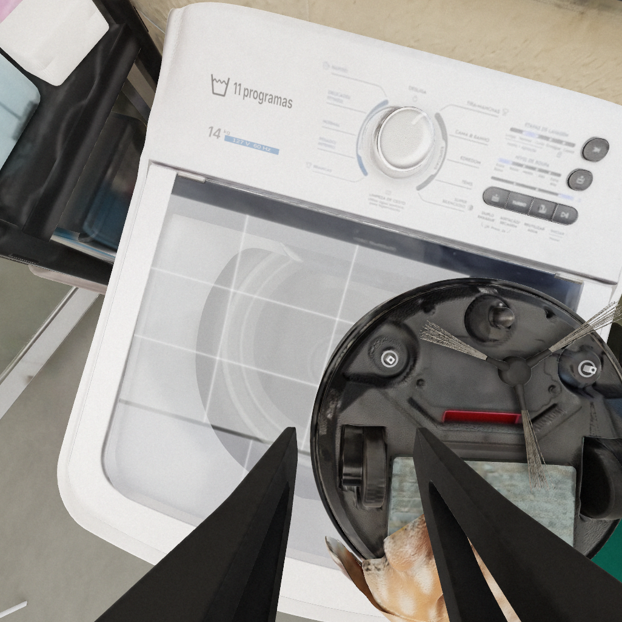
| the white top loading washing machine at column 278, row 140 depth beyond the black side brush at column 510, row 372 | 0.110 m. |
| measured depth of point column 63, row 303 | 1.488 m. |
| the washing machine dial at column 409, row 136 depth | 0.240 m. |
| point column 442, row 119 depth (from camera) | 0.246 m. |
| point column 11, row 208 ↔ the washing machine dial at column 409, row 136 distance | 0.402 m. |
| d(the white top loading washing machine at column 278, row 140, point column 307, row 35) | 0.098 m. |
| the black side brush at column 510, row 372 ↔ point column 63, row 303 distance | 1.913 m. |
| point column 13, row 22 observed depth | 0.291 m. |
